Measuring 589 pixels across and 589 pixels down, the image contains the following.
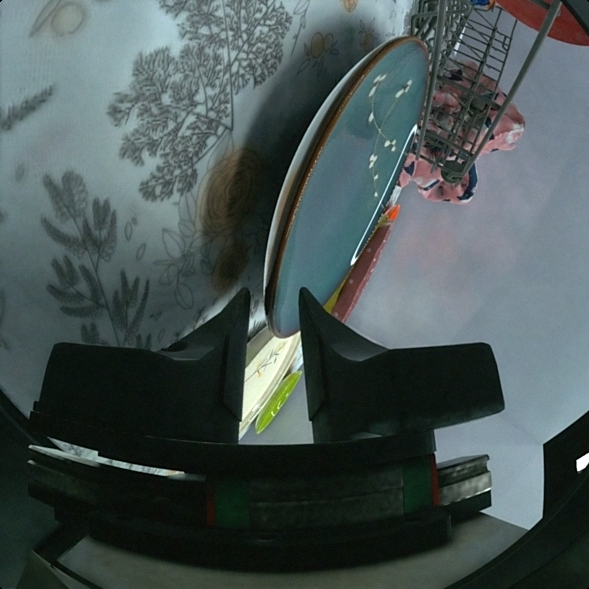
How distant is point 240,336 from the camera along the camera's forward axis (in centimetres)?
11.6

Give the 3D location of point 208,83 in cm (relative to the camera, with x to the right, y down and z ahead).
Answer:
(-2.5, -6.3, 6.6)

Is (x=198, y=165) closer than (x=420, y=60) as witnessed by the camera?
Yes

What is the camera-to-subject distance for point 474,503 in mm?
31

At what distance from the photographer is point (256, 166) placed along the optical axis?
0.114 metres

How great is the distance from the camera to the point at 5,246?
40 millimetres

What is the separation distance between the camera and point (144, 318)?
102 millimetres

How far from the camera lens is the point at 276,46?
7.5 centimetres

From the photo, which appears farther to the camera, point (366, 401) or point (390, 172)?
point (390, 172)

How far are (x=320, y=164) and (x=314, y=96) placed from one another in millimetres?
37

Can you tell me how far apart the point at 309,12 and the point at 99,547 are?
155mm

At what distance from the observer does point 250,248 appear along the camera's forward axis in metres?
0.151

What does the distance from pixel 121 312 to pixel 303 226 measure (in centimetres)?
11.2

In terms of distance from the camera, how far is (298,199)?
88 millimetres

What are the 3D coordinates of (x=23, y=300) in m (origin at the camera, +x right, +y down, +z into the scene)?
(-0.069, 0.001, 0.050)

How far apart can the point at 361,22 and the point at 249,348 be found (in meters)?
0.232

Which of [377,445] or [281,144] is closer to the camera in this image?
[377,445]

